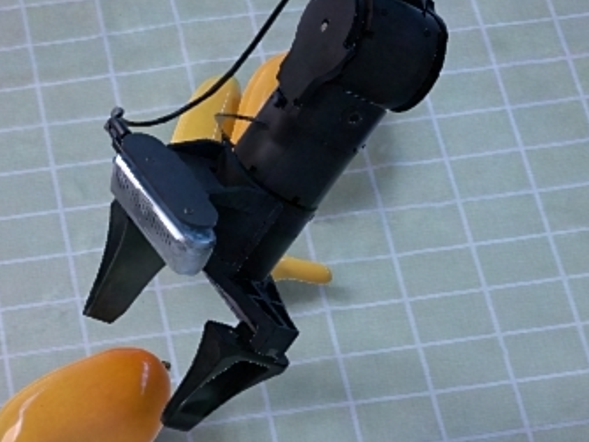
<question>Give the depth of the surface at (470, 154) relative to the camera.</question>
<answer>~2.29m.</answer>
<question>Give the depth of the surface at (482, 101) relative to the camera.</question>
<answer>~2.32m.</answer>
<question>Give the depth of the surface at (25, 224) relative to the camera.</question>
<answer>~2.25m.</answer>
